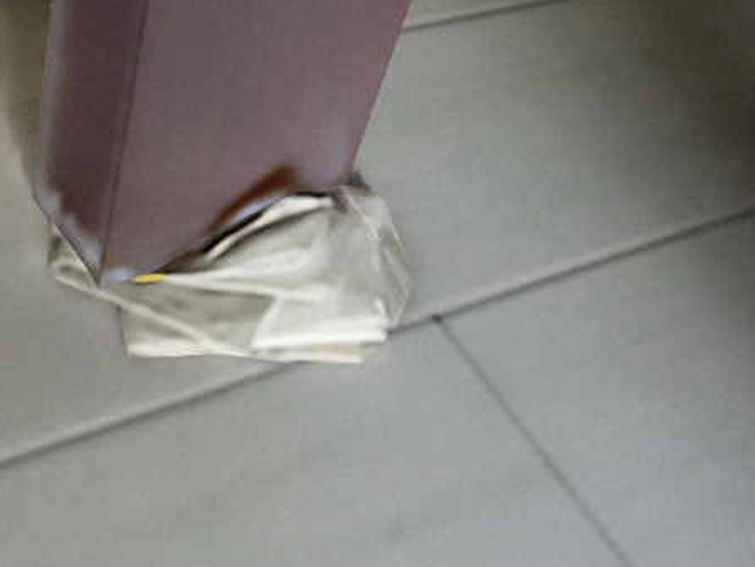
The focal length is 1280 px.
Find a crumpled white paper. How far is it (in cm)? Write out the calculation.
Position in the image: (212, 298)
Edge pixels: (104, 299), (410, 267)
Apparent size = √((410 - 104)² + (299 - 267)²) = 308 px
Physical size ≈ 12.0 cm
Depth = focal length · physical size / apparent size = 1280 · 12.0 / 308 = 49.9 cm
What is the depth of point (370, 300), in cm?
48.1
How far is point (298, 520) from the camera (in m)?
0.423
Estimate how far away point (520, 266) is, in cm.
52.4
